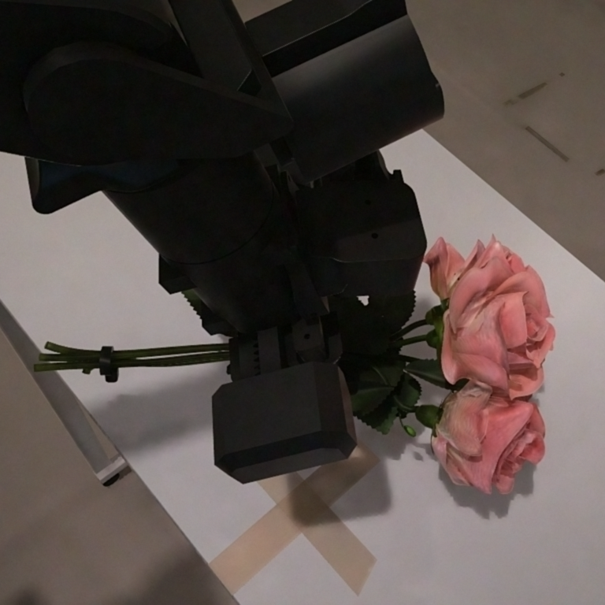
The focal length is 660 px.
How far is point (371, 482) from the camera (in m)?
0.456
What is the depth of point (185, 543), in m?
1.102
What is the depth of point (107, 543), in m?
1.081
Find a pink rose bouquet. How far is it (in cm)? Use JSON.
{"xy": [482, 321], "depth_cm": 36.0}
